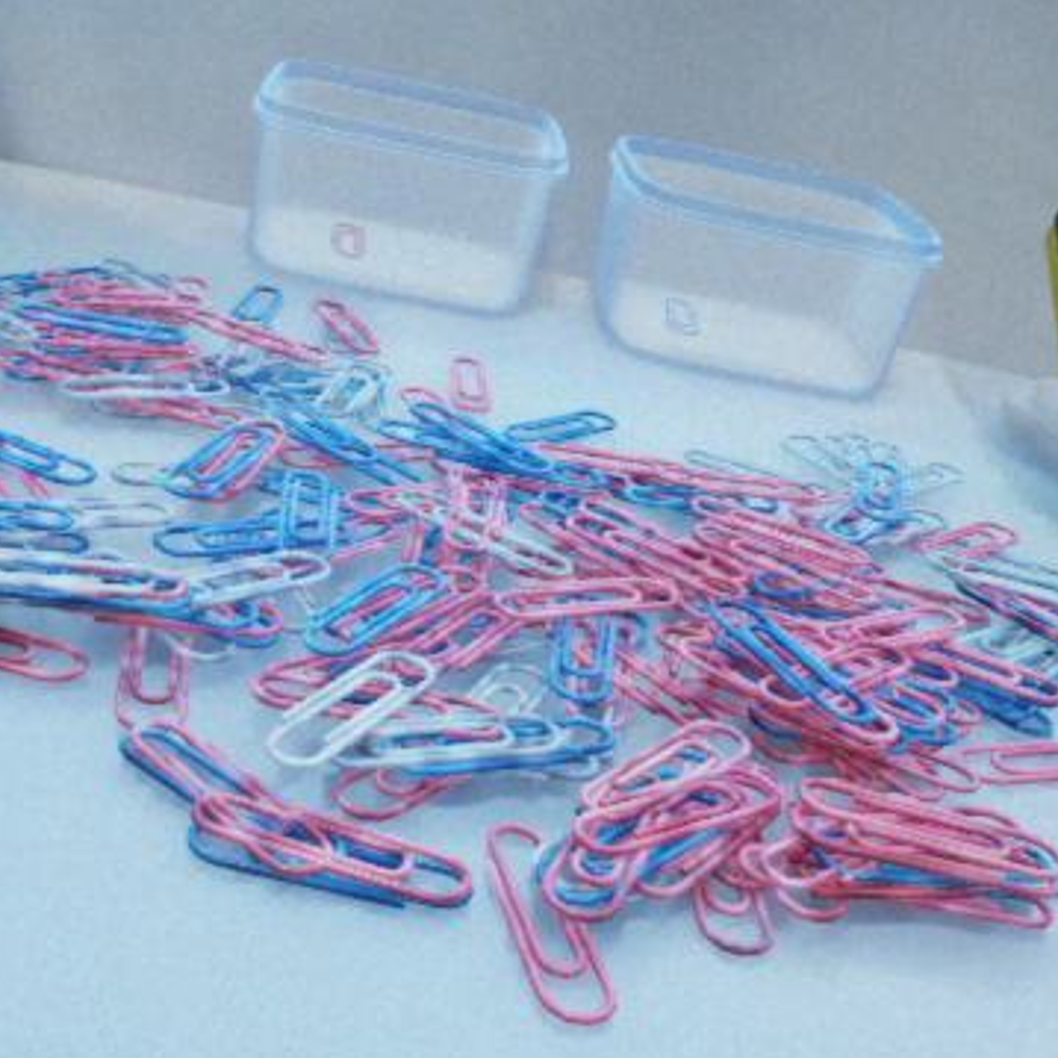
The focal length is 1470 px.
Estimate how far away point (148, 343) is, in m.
0.277
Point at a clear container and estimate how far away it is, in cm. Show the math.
Pixel: (685, 237)
Edge pixels: (598, 236), (916, 303)
Size in pixels = sqrt((916 - 598)^2 + (303 - 236)^2) = 325 px
Actual size: about 7.9 cm
Distance = focal length * actual size / size in pixels = 1470 * 7.9 / 325 = 35.7 cm
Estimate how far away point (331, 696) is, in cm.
17.0
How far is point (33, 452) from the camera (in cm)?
22.8
